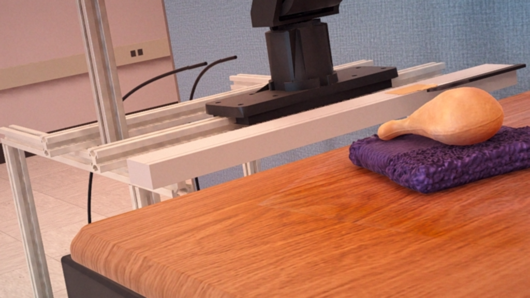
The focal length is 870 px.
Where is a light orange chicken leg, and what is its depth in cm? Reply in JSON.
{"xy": [483, 113], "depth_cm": 52.5}
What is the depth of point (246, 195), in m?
0.569
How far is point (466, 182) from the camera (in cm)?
51.6
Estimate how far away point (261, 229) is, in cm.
49.1
